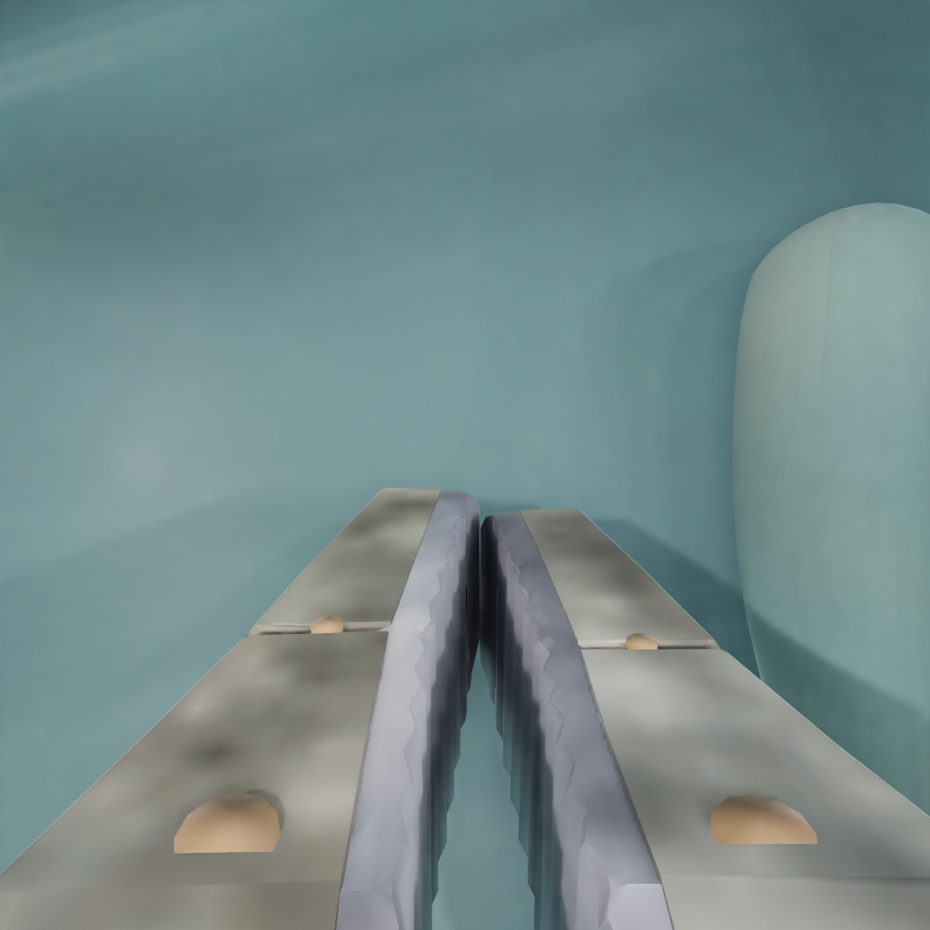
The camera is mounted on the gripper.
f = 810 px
Q1. Which is the closer one to the gripper tips, pixel [609, 24] or pixel [538, 184]?
A1. Pixel [538, 184] is the closer one.

Q2. Left of the end effector or right of it, where's pixel [581, 320]?
A2. Going by the photo, right.

Q3. In the camera's picture, would you move the gripper up or down to point at pixel [581, 320]?
A3. Up.

Q4. Given the gripper's current pointing direction, how far ahead of the fingertips is pixel [581, 320] in centimeters?
A4. Pixel [581, 320] is 3.1 centimetres ahead.

